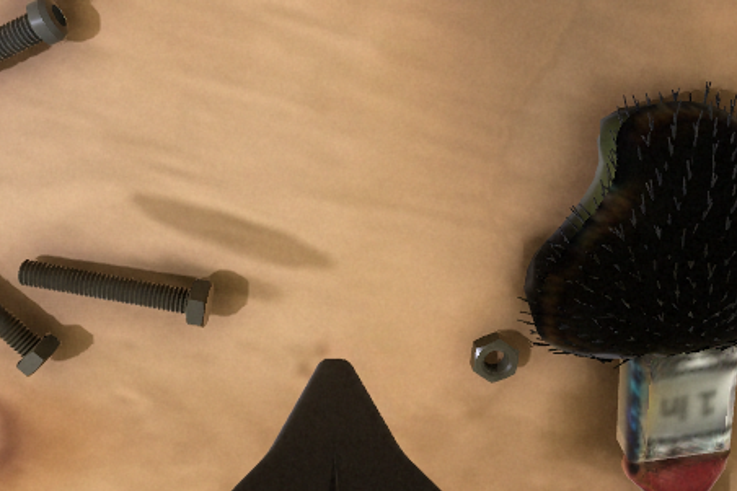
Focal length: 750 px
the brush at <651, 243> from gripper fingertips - 6.4cm
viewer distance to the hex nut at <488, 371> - 17.2cm
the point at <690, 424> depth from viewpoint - 15.7cm
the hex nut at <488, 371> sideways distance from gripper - 3.5cm to the right
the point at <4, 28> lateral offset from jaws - 6.3cm to the left
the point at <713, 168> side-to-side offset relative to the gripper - 6.8cm to the right
